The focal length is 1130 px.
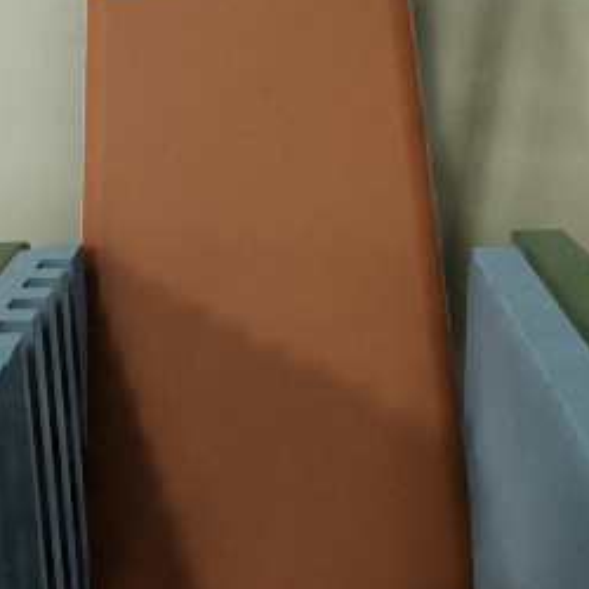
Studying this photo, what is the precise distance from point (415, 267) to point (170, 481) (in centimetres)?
2.2

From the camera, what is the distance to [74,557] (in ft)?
0.237

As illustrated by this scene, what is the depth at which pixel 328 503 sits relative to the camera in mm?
77

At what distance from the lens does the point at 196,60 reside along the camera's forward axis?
7.8 centimetres

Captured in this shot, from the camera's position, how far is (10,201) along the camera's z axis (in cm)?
10.5

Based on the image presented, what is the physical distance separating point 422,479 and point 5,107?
54 mm

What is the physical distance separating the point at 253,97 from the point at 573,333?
29 mm

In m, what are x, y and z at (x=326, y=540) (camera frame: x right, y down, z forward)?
(0.002, 0.017, 0.077)

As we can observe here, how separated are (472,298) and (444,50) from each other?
37mm

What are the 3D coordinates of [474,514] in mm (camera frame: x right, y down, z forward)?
(12, 15, 77)

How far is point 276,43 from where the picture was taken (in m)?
0.078

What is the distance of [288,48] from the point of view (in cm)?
7.8

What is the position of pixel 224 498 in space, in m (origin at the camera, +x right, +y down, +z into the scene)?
(-0.005, 0.014, 0.077)

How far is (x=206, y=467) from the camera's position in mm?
77

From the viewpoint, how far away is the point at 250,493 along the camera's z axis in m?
0.077

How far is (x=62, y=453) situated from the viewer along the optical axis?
69 millimetres
